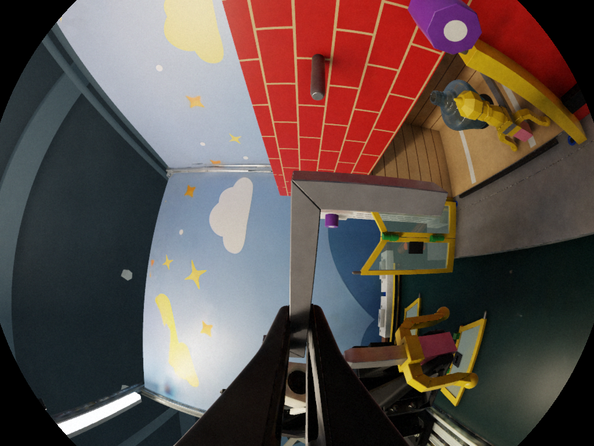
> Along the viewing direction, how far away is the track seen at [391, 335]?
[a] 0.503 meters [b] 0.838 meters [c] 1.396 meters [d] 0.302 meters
[a]
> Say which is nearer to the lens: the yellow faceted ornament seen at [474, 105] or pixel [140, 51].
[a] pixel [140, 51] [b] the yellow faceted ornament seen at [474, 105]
[b]
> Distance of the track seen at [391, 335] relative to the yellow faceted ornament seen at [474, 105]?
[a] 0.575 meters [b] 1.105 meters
[a]
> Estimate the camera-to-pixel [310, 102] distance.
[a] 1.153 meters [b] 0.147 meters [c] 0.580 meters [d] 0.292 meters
[b]
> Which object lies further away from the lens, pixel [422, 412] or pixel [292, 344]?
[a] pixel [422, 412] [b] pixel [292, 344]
[a]
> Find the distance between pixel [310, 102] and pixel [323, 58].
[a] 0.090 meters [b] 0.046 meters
[b]
